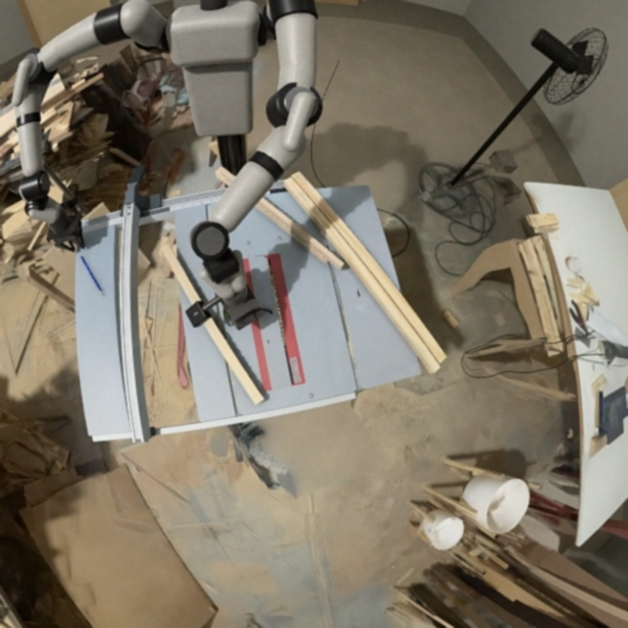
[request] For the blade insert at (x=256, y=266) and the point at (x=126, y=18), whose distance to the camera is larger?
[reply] blade insert at (x=256, y=266)
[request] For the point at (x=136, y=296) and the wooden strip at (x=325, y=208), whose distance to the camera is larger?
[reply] wooden strip at (x=325, y=208)
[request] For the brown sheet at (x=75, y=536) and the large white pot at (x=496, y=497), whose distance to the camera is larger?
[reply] large white pot
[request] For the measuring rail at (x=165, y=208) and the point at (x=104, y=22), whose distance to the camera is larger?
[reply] measuring rail at (x=165, y=208)
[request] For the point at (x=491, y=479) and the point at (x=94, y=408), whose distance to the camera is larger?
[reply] point at (x=491, y=479)
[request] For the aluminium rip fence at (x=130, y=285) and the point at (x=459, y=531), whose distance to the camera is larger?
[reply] point at (x=459, y=531)
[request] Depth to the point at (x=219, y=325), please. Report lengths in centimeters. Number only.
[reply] 75.3
